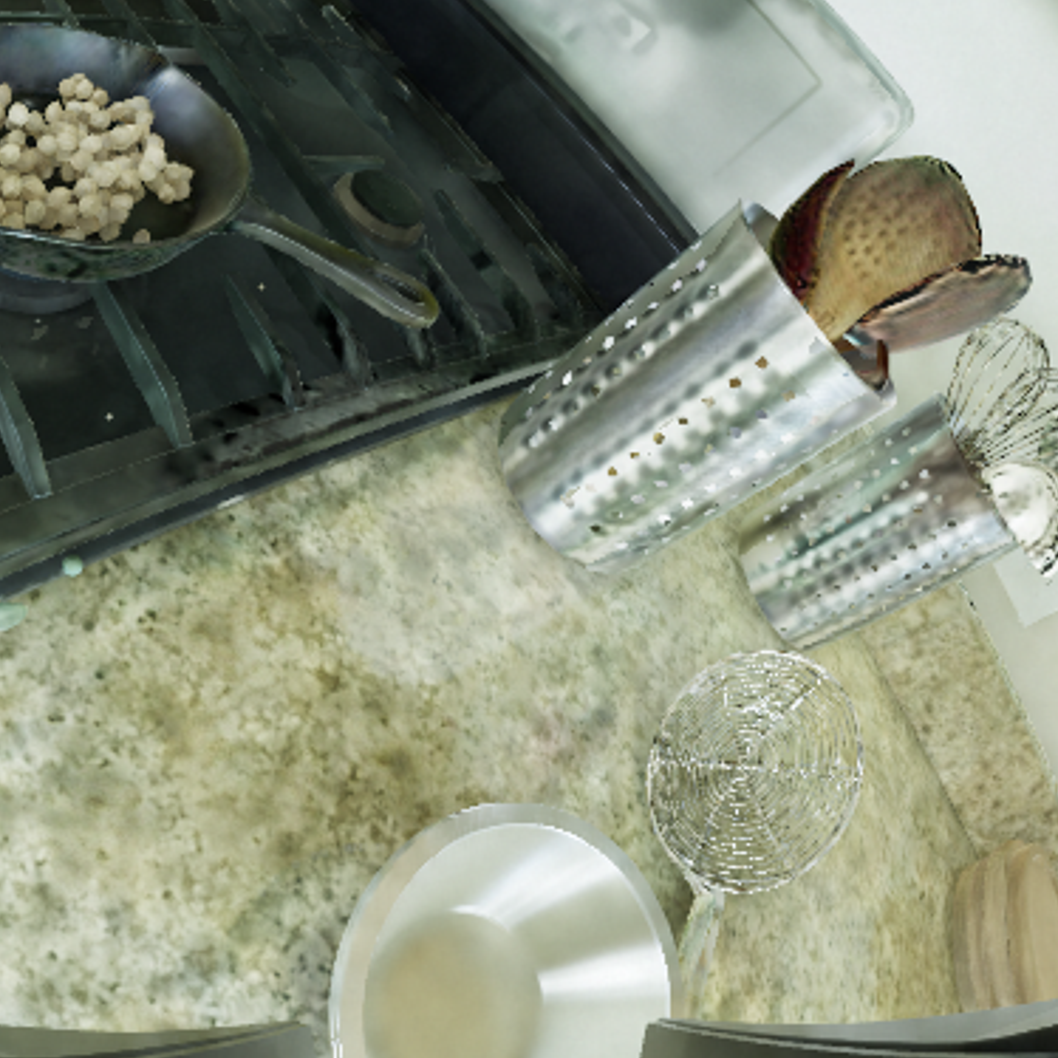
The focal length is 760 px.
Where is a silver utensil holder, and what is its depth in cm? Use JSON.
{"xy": [570, 476], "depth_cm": 36.7}
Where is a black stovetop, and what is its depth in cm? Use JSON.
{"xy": [148, 462], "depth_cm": 24.9}
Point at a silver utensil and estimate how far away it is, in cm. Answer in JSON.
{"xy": [697, 937], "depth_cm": 30.4}
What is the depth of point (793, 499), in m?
0.500
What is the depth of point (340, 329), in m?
0.332
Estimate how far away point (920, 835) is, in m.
0.521
